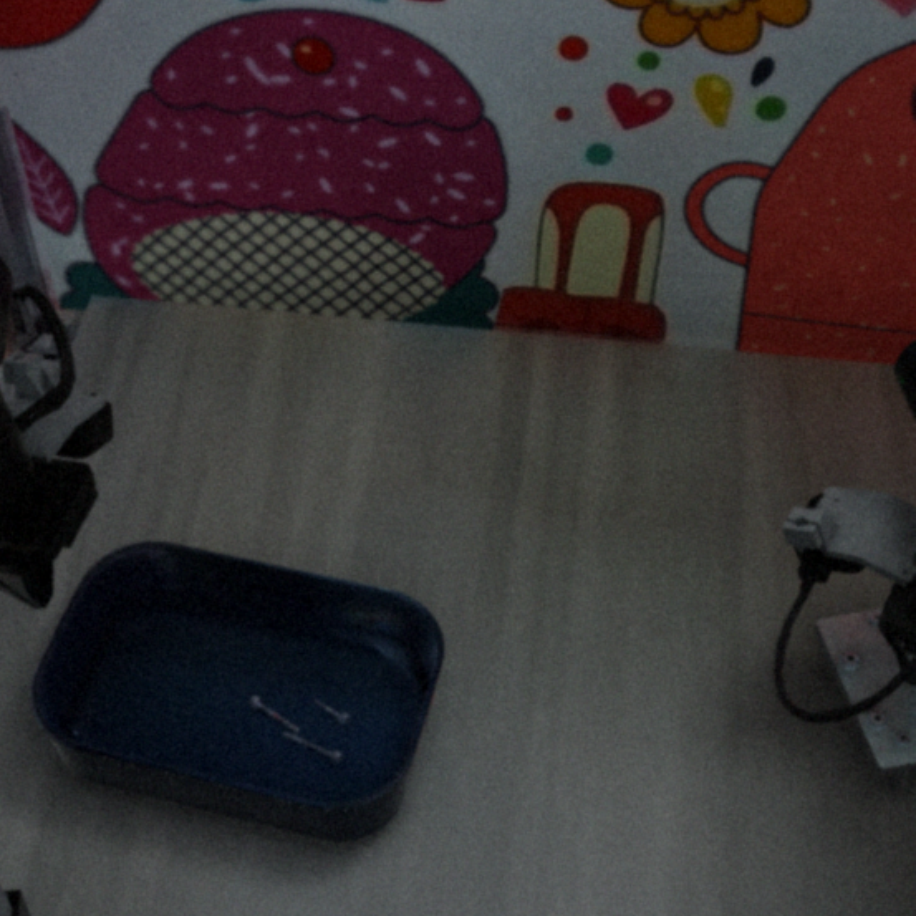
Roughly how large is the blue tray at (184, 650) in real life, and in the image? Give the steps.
Physical size ≈ 25.3 cm
Opposite edges: (49, 640), (425, 731)
Size in the image = √((425 - 49)² + (731 - 640)²) = 387 px
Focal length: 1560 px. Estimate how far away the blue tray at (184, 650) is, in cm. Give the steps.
Depth = focal length × physical size / size in the image = 1560 × 25.3 / 387 = 102.0 cm
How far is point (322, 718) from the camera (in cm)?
102.8
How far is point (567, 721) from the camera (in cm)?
102.4
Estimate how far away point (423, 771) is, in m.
1.004
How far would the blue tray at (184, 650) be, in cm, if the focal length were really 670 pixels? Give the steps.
Depth = focal length × physical size / size in the image = 670 × 25.3 / 387 = 43.8 cm
